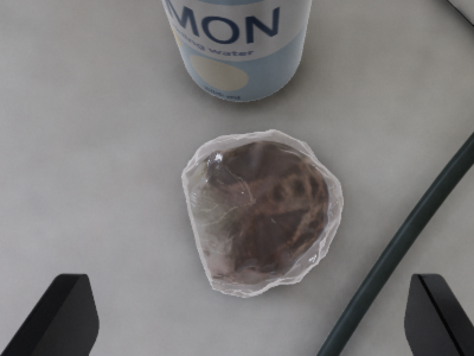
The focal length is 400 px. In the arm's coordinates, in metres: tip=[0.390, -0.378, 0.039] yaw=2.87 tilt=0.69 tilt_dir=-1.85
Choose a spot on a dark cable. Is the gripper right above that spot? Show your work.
Dark cable: at (375, 274)
Where the gripper would land: (256, 268)
Gap right in the image ~ 0.050 m
Gap up in the image ~ -0.002 m
Image right, in the arm's axes = (cos(yaw), sin(yaw)) = (cos(2.87), sin(2.87)) = (-0.963, 0.268)
Image up, in the arm's axes = (-sin(yaw), cos(yaw)) = (-0.268, -0.963)
Move = gap right * image right + gap up * image up = 0.050 * (-0.963, 0.268) + (-0.002) * (-0.268, -0.963) = (-0.048, 0.015) m
Target = tip + move = (0.390, -0.378) + (-0.048, 0.015) = (0.342, -0.363) m
Distance to move = sqrt((-0.048)**2 + 0.015**2) = 0.050 m
Lined up (within 0.02 m)? 0.050 >= 0.02, so no
